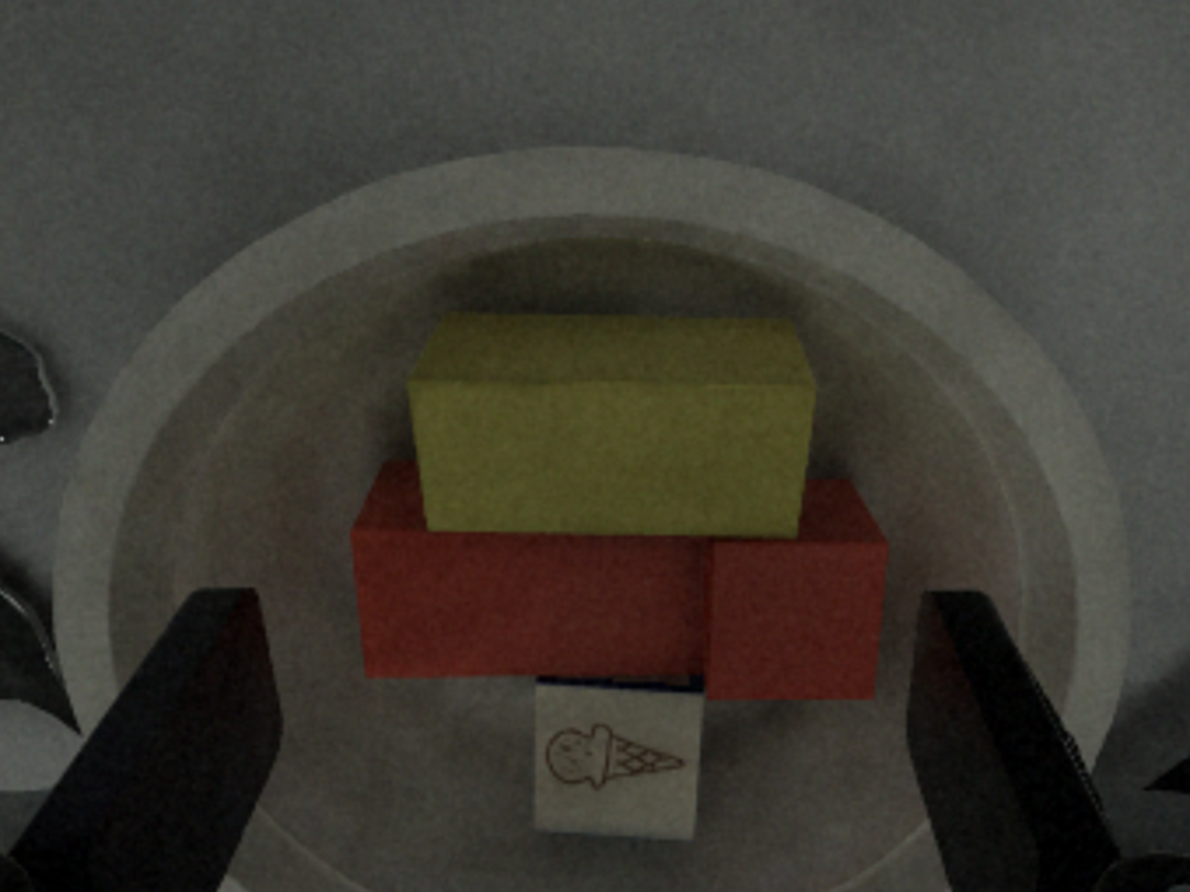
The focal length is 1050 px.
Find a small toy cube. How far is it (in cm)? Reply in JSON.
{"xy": [649, 753], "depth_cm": 18.5}
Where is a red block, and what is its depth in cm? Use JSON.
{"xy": [831, 592], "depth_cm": 17.2}
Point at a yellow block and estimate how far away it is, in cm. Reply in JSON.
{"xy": [488, 407], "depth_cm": 15.5}
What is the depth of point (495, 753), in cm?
21.7
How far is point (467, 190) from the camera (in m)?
0.123
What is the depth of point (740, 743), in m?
0.217
